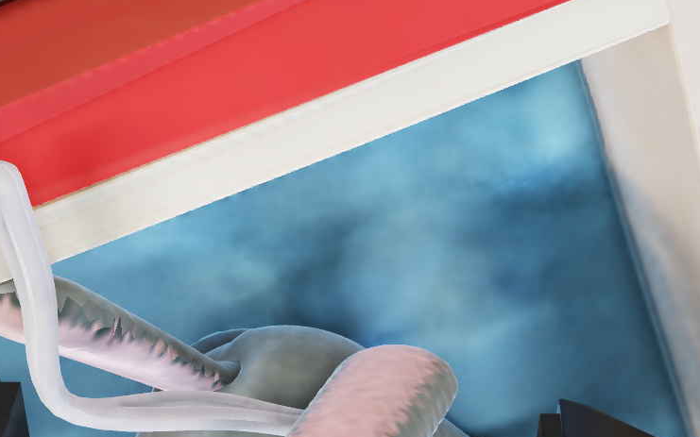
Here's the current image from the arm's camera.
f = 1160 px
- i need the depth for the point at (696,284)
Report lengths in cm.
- about 11.9 centimetres
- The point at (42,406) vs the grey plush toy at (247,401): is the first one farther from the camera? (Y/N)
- Y
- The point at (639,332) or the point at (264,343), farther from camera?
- the point at (639,332)
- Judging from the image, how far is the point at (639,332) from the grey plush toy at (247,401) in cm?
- about 7.5 centimetres
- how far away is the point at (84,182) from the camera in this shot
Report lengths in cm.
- about 8.9 centimetres
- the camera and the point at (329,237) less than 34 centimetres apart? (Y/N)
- Y
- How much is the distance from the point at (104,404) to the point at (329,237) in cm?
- about 6.0 centimetres
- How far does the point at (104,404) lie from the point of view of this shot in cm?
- about 9.5 centimetres
